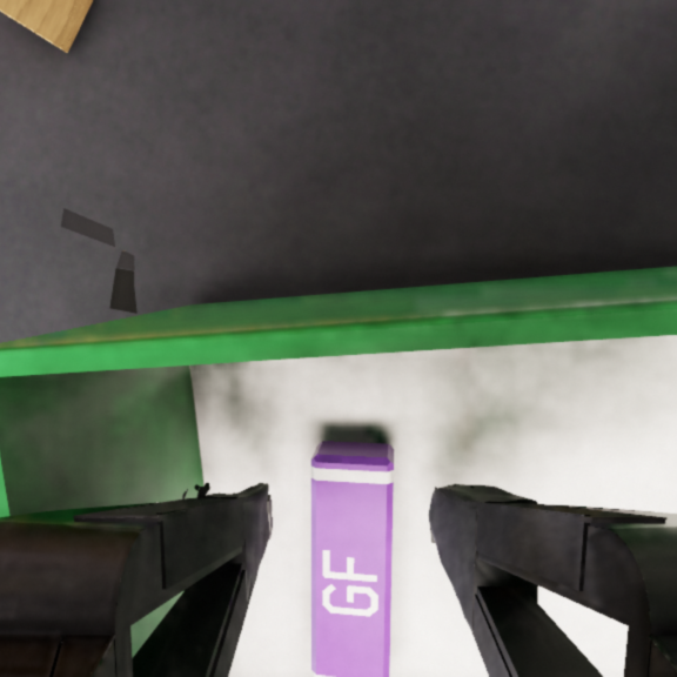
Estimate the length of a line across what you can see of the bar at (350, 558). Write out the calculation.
Real size ~ 2.0 cm
Edges: (311, 558), (392, 558)
Apparent size = 392 - 311 = 81 px
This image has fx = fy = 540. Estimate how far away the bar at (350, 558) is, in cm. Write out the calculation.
Depth = focal length * real size / apparent size = 540 * 2.0 / 81 = 13.3 cm
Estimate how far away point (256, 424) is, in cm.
14.4
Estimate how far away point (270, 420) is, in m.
0.144
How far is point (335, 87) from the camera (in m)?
0.144
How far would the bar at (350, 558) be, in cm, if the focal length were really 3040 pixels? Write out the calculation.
Depth = focal length * real size / apparent size = 3040 * 2.0 / 81 = 75.1 cm
